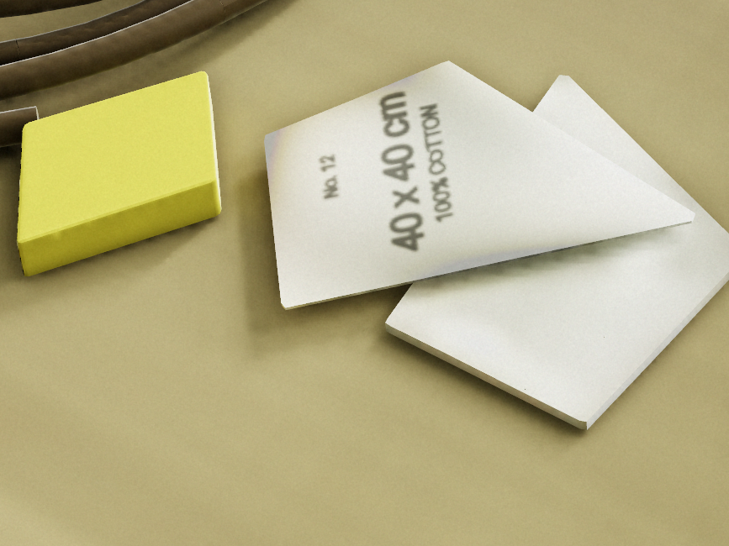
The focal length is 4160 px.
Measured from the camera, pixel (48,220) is 0.70m away.
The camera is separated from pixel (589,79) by 0.72m.
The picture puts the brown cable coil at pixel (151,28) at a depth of 0.72m.
